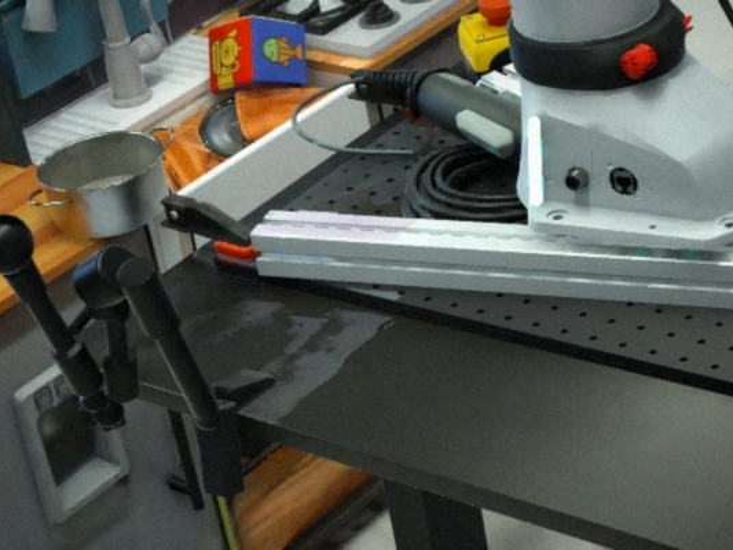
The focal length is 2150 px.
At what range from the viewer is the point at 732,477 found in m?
1.415

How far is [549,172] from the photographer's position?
161.3cm

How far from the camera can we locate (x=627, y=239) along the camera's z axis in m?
1.575

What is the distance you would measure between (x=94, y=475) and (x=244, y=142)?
418 mm

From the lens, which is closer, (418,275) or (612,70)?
(612,70)

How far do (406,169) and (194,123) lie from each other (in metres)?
0.635

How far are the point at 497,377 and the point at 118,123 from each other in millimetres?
939

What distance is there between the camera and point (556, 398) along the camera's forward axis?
1534 mm

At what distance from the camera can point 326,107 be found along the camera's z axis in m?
2.385

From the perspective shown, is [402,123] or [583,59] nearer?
[583,59]

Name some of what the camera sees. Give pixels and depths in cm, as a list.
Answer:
- silver pot (125, 167): 224.7 cm
- faucet lever (147, 48): 243.0 cm
- plush cube (270, 58): 241.7 cm
- stove knob (374, 15): 247.5 cm

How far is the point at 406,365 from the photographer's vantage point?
1.608m

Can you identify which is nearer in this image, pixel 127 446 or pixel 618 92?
pixel 618 92

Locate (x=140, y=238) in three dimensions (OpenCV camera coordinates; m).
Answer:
(-0.234, -0.038, 2.235)

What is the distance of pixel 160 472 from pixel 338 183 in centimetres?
58.8

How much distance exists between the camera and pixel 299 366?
5.358 feet

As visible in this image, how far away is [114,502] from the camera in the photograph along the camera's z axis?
2288mm

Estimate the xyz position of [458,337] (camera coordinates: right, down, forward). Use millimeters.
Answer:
(70, 47, 1630)
